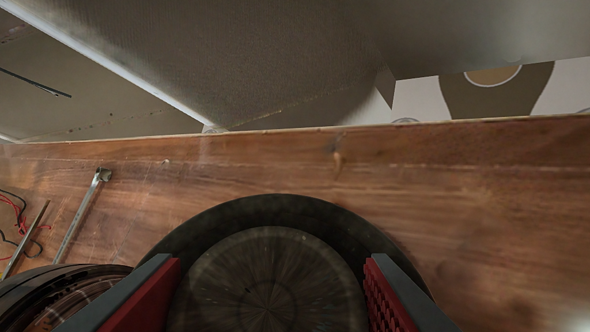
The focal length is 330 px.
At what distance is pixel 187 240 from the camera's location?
0.139 metres

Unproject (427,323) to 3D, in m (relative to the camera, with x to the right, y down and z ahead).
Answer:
(0.027, 0.032, 0.068)

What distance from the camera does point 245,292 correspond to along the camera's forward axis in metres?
0.098

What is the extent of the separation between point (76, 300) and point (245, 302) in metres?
0.125

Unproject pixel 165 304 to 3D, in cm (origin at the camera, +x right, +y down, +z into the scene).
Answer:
(-3.7, 3.9, 9.5)

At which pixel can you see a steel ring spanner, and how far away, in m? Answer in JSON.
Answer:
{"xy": [106, 173], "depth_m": 0.386}

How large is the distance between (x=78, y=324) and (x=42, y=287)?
146 mm

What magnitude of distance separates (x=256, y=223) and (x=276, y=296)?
4.5cm

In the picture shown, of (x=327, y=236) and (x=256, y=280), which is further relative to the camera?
(x=327, y=236)

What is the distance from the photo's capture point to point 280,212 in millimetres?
148

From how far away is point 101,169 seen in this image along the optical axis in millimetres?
383

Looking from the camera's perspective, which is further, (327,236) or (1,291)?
(1,291)

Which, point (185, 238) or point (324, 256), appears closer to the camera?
point (324, 256)

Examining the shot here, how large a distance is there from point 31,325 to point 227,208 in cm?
11.1

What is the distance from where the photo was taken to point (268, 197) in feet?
0.505

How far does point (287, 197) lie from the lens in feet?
0.504

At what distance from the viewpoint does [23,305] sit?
167mm

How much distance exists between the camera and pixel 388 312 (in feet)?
0.257
